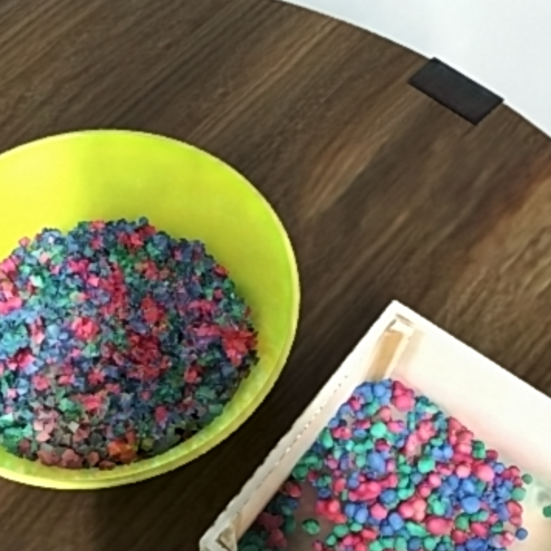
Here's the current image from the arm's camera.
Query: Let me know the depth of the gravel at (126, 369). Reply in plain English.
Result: Roughly 0.35 m from the viewpoint.
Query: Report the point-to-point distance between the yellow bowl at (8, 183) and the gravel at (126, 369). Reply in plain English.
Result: Approximately 0.11 m.
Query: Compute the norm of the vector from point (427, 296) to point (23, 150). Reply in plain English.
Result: Just about 0.21 m.
